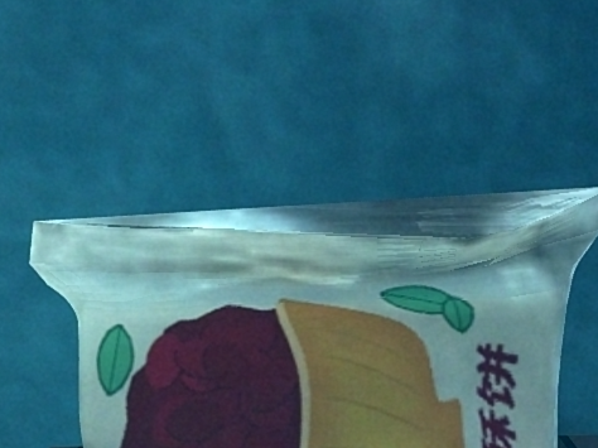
- further back: point x=183, y=139 or point x=244, y=277: point x=183, y=139
- point x=371, y=213 depth value: 13.6 cm
- point x=101, y=353 depth from viewpoint: 14.1 cm
- point x=491, y=366 observed depth: 13.4 cm
- point x=192, y=403 depth: 13.8 cm
- distance between point x=244, y=277 and point x=183, y=139: 15.6 cm
